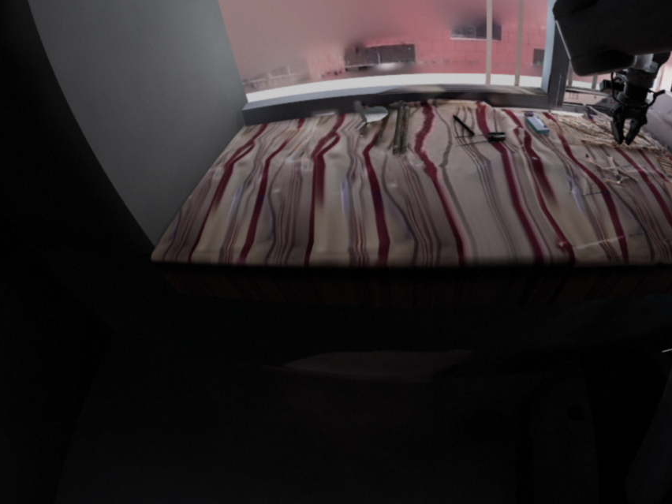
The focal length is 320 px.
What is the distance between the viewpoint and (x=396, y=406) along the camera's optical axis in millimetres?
1043

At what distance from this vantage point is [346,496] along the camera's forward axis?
85.6cm

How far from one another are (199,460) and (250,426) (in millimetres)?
268

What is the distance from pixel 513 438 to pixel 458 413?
22.3 cm

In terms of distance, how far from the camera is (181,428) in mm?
1095

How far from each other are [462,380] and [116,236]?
1211 millimetres

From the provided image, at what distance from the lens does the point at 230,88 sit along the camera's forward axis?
1.017 meters

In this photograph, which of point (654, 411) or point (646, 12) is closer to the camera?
point (646, 12)

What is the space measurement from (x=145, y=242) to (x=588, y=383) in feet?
4.357

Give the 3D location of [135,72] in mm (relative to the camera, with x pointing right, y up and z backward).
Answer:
(-499, 422, -593)

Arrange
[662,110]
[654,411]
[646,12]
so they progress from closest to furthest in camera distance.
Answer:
[646,12] → [654,411] → [662,110]

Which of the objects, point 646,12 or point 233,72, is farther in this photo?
point 233,72

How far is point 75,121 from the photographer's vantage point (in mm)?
467

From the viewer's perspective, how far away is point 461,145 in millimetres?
757

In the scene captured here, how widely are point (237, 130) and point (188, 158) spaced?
12.12 inches

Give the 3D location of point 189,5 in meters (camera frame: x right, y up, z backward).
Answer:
(-0.468, 0.742, -0.711)

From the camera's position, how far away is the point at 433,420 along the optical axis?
0.980m

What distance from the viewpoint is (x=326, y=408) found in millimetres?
1085

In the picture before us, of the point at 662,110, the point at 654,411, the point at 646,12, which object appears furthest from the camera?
the point at 662,110

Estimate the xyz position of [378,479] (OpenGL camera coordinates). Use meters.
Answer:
(0.125, -0.756, -0.880)

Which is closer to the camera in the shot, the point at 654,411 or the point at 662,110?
the point at 654,411

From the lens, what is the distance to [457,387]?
1.036 meters

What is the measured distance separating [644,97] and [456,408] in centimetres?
108.0
